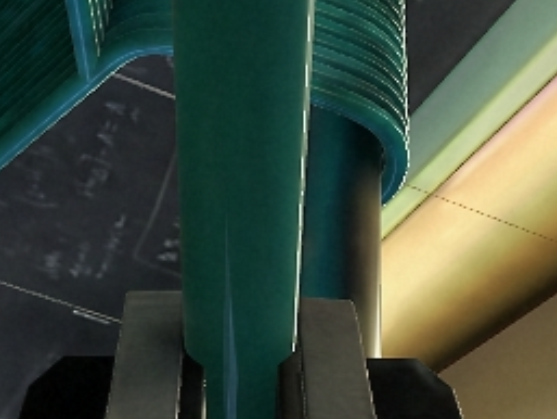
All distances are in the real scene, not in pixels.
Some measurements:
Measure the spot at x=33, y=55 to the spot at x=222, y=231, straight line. 39.2 cm
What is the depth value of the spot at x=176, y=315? 8.9 cm
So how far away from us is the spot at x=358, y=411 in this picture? 7.8 cm
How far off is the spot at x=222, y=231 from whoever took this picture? 7.4 cm
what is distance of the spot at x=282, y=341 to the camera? 8.1 cm
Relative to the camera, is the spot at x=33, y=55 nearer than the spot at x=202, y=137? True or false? false
